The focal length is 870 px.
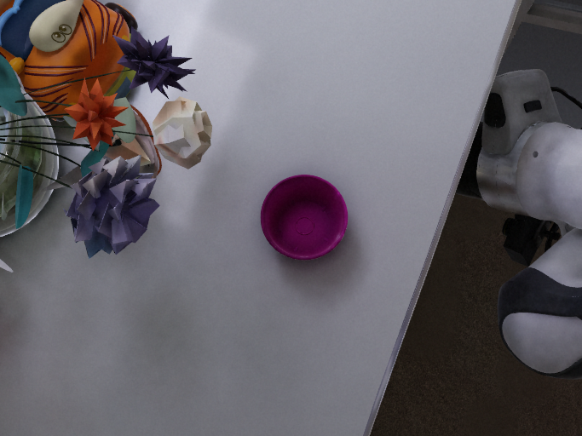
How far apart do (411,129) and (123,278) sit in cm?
23.6

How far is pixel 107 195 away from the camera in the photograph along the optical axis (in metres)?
0.54

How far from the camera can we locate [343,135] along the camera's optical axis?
0.64m

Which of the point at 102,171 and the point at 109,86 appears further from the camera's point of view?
the point at 109,86

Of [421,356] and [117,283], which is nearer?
[117,283]

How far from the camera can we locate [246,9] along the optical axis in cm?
66.7

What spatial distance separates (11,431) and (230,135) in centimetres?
25.8

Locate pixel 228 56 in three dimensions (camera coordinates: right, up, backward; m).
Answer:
(-0.047, 0.122, -0.659)

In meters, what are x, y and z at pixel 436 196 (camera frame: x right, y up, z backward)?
(0.106, 0.016, -0.633)

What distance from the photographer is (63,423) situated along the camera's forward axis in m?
0.61

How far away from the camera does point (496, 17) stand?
2.167 ft

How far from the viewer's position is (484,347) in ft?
5.48

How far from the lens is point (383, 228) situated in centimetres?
62.9

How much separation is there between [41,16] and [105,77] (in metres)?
0.06

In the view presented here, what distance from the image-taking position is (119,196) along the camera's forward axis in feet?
1.69

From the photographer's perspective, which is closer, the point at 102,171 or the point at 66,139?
the point at 102,171

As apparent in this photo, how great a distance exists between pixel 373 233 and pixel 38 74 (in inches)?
10.23
